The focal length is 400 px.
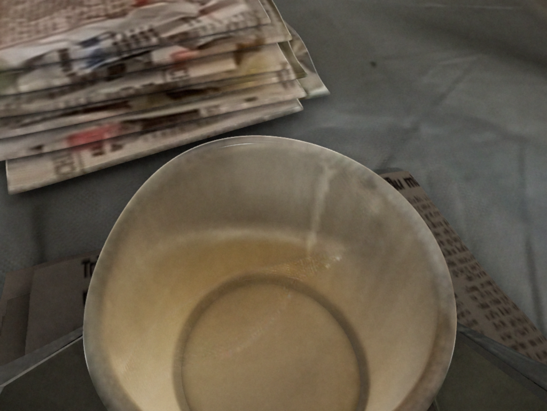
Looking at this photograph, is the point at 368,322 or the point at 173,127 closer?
the point at 368,322

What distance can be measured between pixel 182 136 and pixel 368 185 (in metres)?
0.123

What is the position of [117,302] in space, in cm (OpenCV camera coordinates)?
(-3.3, 2.1, 8.6)

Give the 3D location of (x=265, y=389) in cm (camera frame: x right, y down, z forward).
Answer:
(-0.3, 5.6, 12.3)

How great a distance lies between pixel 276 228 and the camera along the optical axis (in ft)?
0.415

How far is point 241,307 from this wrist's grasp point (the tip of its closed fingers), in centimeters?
2.6

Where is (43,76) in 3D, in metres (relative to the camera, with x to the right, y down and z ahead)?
(-0.109, -0.061, 0.190)

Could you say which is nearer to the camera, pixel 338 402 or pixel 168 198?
pixel 168 198

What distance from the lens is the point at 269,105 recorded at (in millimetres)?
214

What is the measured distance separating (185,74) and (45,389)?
161 mm

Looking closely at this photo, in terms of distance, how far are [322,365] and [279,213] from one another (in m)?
0.051

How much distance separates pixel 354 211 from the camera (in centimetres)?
10.7

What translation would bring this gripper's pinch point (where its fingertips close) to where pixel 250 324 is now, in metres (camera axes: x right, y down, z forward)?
(-0.007, 0.010, 0.019)

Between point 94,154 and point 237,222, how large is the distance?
102 millimetres

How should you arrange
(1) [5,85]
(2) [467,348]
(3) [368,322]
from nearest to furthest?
(2) [467,348], (3) [368,322], (1) [5,85]

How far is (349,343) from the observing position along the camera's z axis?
13.2cm

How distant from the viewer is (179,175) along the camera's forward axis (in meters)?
0.100

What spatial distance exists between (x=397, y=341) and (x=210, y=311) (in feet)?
0.210

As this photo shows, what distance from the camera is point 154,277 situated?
0.106 meters

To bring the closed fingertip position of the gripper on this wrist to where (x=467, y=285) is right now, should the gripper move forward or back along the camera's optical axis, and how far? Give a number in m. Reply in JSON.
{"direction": "forward", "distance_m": 0.040}

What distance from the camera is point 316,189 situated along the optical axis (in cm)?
11.0

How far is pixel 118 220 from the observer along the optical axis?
0.090 m

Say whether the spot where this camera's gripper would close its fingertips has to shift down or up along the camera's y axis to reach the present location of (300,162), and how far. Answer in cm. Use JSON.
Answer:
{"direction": "up", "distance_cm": 4.1}

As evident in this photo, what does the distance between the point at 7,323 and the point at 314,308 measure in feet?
0.357

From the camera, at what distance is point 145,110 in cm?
20.0

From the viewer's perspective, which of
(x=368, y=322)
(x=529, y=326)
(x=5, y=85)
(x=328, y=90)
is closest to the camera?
(x=368, y=322)

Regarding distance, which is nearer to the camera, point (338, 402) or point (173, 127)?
point (338, 402)
